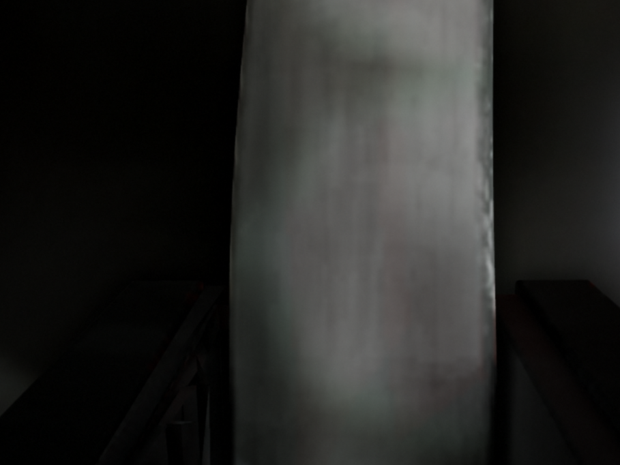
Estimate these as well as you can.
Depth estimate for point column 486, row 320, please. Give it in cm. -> 6.4 cm
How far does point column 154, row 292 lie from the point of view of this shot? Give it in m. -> 0.077 m
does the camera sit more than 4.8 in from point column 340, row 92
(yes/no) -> No
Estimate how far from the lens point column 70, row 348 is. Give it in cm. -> 6.3 cm
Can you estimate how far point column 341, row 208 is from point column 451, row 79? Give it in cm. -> 1.1 cm
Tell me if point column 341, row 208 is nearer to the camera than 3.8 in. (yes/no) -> Yes
